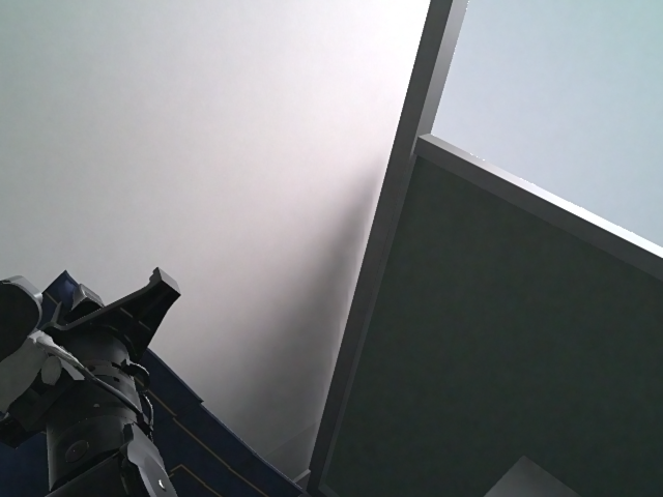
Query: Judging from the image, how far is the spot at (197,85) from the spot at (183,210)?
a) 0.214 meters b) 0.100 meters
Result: a
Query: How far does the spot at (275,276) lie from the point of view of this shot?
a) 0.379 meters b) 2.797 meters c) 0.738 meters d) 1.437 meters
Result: d
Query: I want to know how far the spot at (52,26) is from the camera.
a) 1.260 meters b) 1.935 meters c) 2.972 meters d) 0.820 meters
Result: d
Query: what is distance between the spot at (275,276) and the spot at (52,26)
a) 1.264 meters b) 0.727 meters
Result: b
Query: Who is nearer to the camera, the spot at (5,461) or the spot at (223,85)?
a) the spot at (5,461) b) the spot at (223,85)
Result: a
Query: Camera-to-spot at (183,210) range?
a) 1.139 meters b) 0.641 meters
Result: a
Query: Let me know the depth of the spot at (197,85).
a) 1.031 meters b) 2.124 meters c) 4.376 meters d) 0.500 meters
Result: a
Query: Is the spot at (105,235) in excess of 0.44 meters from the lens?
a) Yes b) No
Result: a
